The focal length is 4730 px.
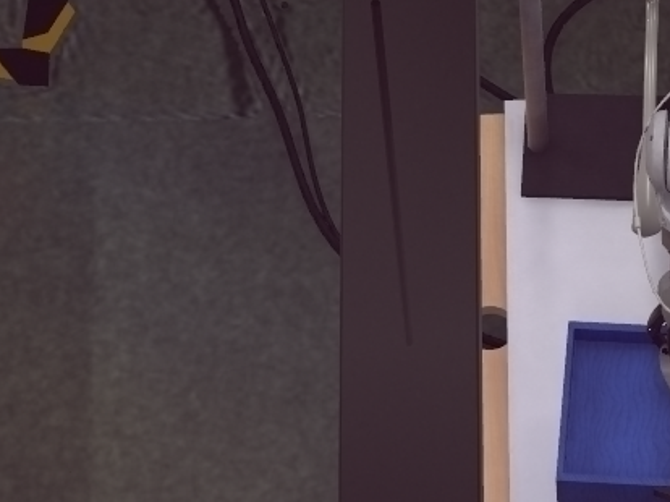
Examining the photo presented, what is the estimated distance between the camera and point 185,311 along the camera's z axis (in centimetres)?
545.2

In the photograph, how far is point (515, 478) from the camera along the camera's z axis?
4.613 m

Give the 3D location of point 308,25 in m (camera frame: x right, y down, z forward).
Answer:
(-0.032, -0.269, 5.639)

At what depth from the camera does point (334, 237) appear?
5.479 m

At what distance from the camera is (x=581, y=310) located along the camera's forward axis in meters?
4.702

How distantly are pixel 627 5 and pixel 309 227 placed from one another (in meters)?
0.480

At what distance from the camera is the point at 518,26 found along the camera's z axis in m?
5.625

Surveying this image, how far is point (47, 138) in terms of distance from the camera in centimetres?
557.5

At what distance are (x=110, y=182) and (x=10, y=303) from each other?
196mm

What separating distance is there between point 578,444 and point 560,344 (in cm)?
24.8

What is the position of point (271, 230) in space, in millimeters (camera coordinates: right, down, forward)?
(-74, -24, 5501)

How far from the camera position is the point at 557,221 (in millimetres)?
4754

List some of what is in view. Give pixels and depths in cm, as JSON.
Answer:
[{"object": "metal stand", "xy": [601, 151], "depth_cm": 478.4}]

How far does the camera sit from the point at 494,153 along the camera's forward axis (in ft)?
15.824

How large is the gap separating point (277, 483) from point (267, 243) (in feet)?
1.024
